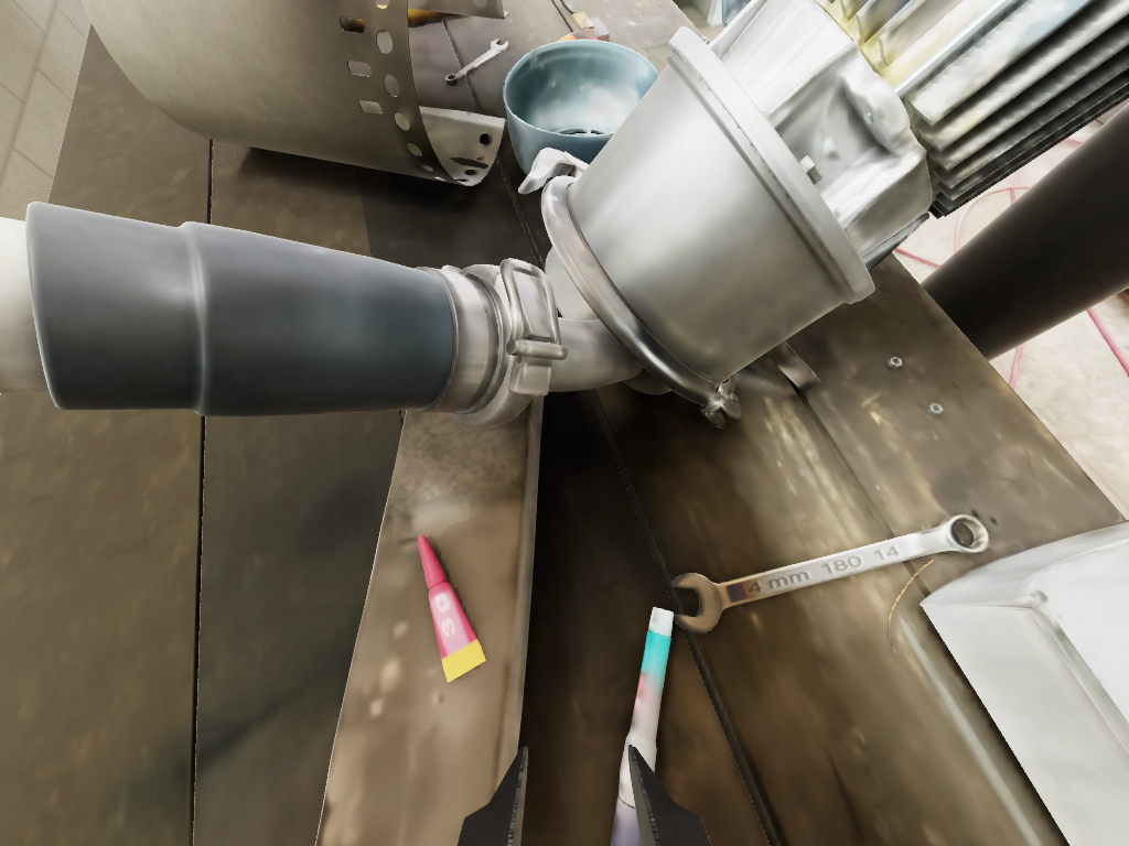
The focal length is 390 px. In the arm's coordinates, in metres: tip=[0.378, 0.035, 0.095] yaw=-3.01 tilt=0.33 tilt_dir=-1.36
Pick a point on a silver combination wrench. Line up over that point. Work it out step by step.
Silver combination wrench: pixel (816, 574)
Where the gripper would land: (576, 678)
Error right in the picture ≈ 0.153 m
Error up in the picture ≈ 0.059 m
Picture right, in the arm's axes = (cos(yaw), sin(yaw)) = (cos(-3.01), sin(-3.01)) = (-0.991, -0.131)
Picture up, in the arm's axes = (-sin(yaw), cos(yaw)) = (0.131, -0.991)
Move = error right × picture right + error up × picture up = 0.153 × (-0.991, -0.131) + 0.059 × (0.131, -0.991) = (-0.144, -0.079) m
New position = tip + move = (0.378, 0.035) + (-0.144, -0.079) = (0.234, -0.044) m
Length of the move = √((-0.144)² + (-0.079)²) = 0.164 m
Lined up already (within 0.02 m)? 0.164 ≥ 0.02, so no
